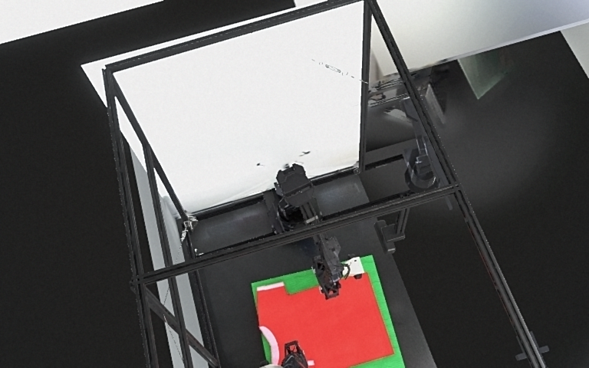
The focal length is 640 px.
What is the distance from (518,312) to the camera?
4.255 ft

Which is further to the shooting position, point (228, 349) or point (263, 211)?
point (263, 211)

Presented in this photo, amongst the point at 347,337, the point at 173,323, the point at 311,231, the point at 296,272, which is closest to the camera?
the point at 311,231

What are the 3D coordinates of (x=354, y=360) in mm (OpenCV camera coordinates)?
(208, 611, 2217)

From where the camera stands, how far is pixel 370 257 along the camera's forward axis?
2378mm

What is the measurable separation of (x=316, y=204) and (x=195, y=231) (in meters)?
0.489

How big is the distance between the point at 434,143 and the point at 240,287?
1.198 m

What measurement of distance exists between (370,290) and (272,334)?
38.5 cm

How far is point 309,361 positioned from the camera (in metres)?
2.185

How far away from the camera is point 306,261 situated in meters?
2.462

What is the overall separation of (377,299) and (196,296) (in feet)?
2.234

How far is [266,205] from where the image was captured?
2.572 meters

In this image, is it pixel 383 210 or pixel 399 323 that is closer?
pixel 383 210

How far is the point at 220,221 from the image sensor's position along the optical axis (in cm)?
255.5

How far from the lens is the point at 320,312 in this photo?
2.296m

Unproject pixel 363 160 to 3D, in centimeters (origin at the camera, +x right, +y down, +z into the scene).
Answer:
(27.0, -9.1, 249.6)

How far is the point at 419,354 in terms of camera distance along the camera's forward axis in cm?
228.6

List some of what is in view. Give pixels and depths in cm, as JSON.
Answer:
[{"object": "board", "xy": [367, 260], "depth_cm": 237.3}]
